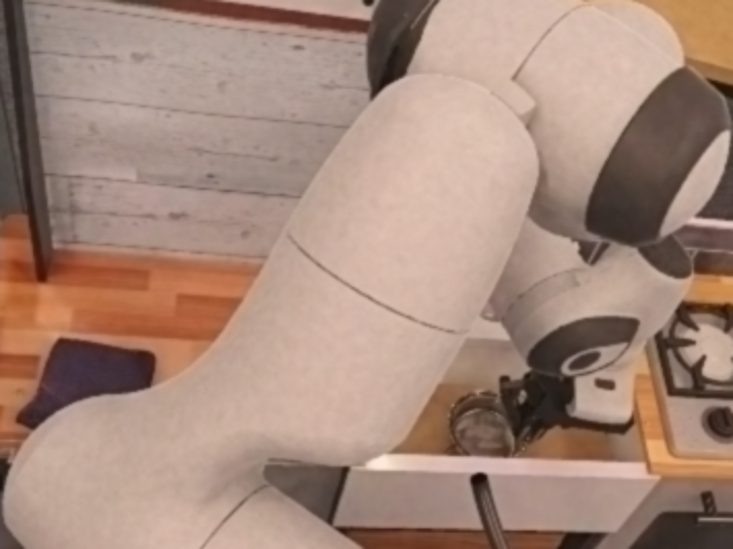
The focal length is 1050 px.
I'd like the distance from the camera to the point at (x=366, y=533).
127.2 centimetres.

What's the depth of the point at (x=347, y=261) in this frame?
49.5 centimetres.

Which is closer: the point at (x=391, y=209), the point at (x=595, y=308)?
The point at (x=391, y=209).

Estimate the distance that separates the point at (x=581, y=405) and the point at (x=566, y=296).
14.0 centimetres.

how far is it the point at (x=366, y=533) to the point at (x=391, y=209)
85.7 centimetres.

Looking at this photo, would you say the point at (x=566, y=296) is nearer to the camera than the point at (x=575, y=71)? Answer yes or no.
No.

Distance of the point at (x=581, y=405) from the lens?
99.4 centimetres.

